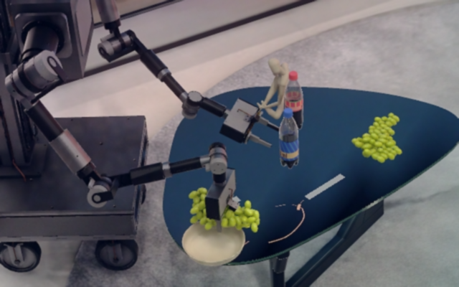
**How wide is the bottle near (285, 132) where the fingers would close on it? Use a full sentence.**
In reality, the bottle near (285, 132) is 0.2 ft wide.

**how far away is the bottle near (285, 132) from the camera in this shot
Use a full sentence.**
Looking through the camera, the bottle near (285, 132) is about 12.4 ft away.

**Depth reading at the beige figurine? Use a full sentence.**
The depth of the beige figurine is 13.1 ft.

